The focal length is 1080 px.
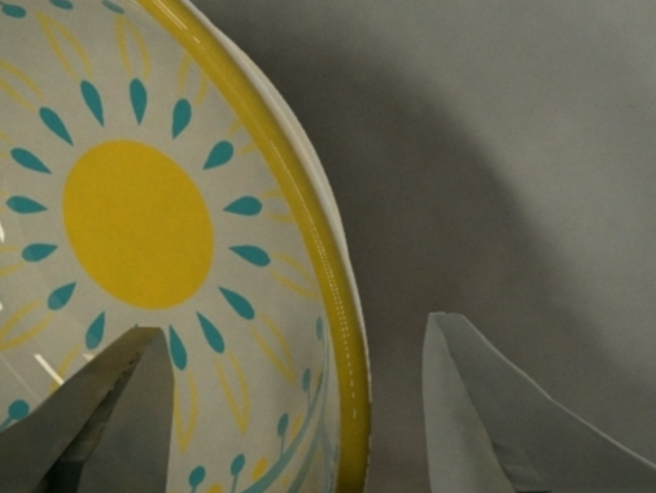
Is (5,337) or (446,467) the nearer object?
(446,467)

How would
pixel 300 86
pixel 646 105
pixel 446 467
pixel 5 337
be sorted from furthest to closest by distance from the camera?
pixel 5 337
pixel 300 86
pixel 646 105
pixel 446 467

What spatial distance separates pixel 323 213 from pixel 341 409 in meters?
0.023

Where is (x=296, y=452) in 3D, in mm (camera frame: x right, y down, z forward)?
(-5, 30, 158)

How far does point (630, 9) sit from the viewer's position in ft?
0.494

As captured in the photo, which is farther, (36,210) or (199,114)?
(36,210)

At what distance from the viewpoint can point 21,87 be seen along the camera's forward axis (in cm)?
18.1

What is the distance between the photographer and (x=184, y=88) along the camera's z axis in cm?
16.8

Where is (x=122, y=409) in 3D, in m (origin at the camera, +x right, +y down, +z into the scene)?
(-0.022, 0.017, 0.114)

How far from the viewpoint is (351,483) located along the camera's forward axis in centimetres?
12.6

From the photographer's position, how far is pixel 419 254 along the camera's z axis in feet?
0.580

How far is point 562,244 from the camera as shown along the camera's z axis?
166 millimetres

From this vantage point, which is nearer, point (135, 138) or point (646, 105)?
point (646, 105)

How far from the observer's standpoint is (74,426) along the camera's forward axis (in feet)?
0.332

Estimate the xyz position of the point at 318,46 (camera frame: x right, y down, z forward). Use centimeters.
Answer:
(-0.2, -3.2, 17.1)

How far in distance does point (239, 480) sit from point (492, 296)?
5.0 centimetres

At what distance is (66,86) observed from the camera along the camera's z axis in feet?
0.585

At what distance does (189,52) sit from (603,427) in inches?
3.80

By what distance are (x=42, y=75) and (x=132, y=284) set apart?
3.9 centimetres

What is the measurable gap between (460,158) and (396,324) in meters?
0.032

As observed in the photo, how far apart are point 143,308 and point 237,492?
3.8 cm

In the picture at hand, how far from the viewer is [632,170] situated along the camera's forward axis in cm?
15.8

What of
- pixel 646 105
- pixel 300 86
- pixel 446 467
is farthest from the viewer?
pixel 300 86
